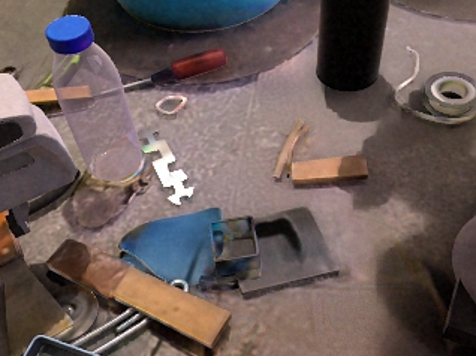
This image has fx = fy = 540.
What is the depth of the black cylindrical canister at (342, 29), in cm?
61.1
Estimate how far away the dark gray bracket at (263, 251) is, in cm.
53.1
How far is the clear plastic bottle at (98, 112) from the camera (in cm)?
52.3
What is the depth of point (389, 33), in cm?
75.0
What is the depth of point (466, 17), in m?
0.76
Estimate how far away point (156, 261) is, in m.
0.52
